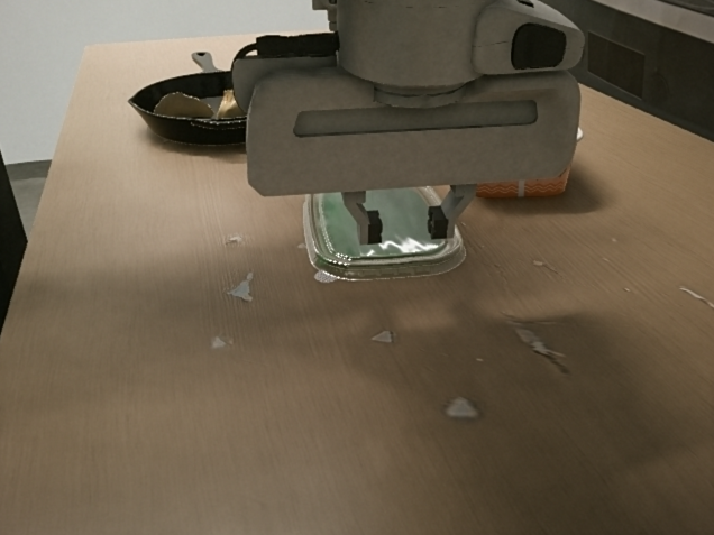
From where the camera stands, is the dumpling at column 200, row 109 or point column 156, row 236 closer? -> Point column 156, row 236.
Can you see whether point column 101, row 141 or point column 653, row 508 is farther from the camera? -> Point column 101, row 141.
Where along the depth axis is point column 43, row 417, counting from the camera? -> ~357 mm.
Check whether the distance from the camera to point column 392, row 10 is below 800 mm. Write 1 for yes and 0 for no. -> 1
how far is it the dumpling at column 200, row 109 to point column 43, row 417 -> ~512 mm.
